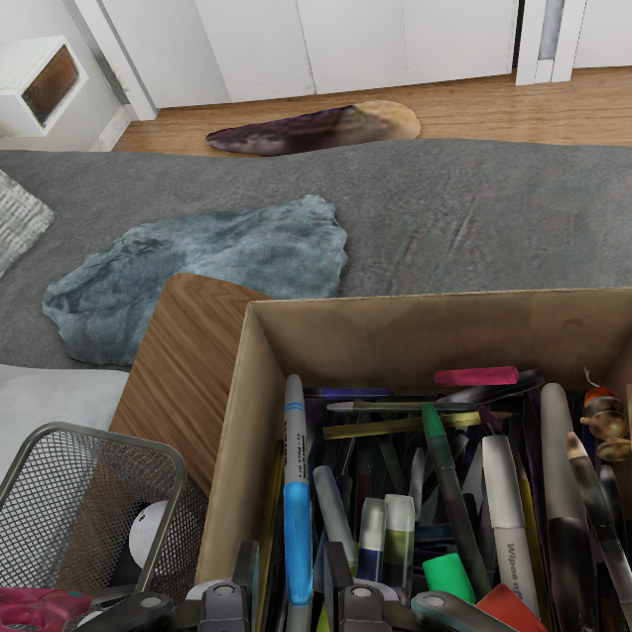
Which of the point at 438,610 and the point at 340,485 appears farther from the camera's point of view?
the point at 340,485

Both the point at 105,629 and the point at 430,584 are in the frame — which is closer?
the point at 105,629

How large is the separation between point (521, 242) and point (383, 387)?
76.6cm

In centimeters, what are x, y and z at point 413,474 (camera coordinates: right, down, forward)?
(5.3, 8.7, 29.0)

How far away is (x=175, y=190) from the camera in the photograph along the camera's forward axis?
4.349ft

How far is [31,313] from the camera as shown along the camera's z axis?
1.14 m

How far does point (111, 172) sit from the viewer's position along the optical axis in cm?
143.3

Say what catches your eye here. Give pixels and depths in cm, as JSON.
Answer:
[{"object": "pen", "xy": [431, 423], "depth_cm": 29.2}, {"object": "wire basket", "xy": [125, 568], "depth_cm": 33.1}, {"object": "pink handled scissors", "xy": [50, 603], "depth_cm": 23.9}]

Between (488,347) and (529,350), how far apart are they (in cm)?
2.2

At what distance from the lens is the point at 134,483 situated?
324 mm

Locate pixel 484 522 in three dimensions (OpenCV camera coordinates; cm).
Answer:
(8.5, 10.5, 26.9)

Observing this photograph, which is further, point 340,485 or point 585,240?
point 585,240

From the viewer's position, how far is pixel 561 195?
1080 mm

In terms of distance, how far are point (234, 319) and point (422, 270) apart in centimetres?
66.1

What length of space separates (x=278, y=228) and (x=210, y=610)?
1003 mm

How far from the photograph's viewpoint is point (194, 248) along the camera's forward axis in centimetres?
113.3

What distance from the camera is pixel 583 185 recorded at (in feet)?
3.58

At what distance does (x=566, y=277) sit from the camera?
95.9 centimetres
